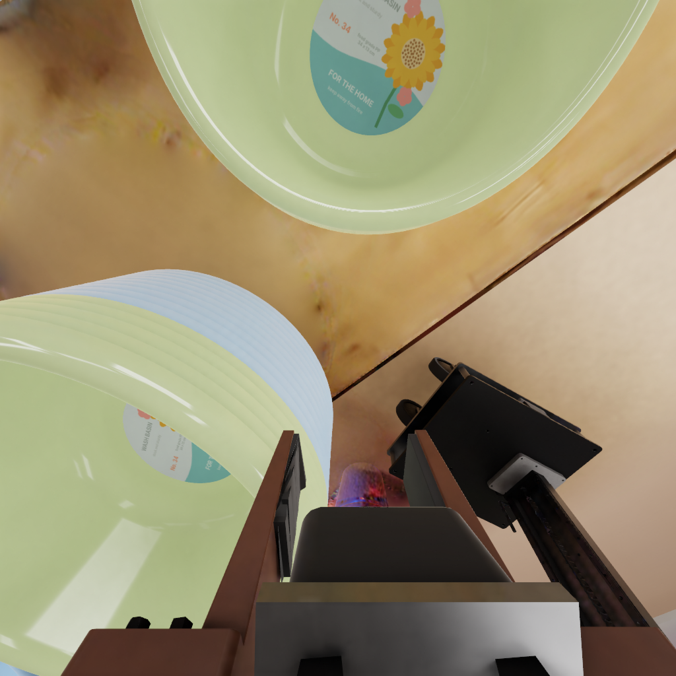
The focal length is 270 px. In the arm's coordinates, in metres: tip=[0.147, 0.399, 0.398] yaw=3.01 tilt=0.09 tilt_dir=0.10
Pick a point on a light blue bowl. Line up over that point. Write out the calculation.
Light blue bowl: pixel (255, 364)
Where the gripper would land: (360, 298)
Gap right in the picture: about -0.074 m
Gap up in the picture: about -0.001 m
Picture right, in the arm's axes = (cos(yaw), sin(yaw)) = (cos(3.01), sin(3.01)) = (-0.991, 0.131)
Picture up, in the arm's axes = (-sin(yaw), cos(yaw)) = (-0.131, -0.991)
Move = gap right * picture right + gap up * picture up = -0.074 * (-0.991, 0.131) + (-0.001) * (-0.131, -0.991) = (0.073, -0.009) m
Target = tip + move = (0.147, 0.399) + (0.073, -0.009) = (0.220, 0.390) m
Distance to move = sqrt(0.073^2 + (-0.009)^2) = 0.074 m
Lined up before moving (within 0.02 m)? 0.074 >= 0.02, so no
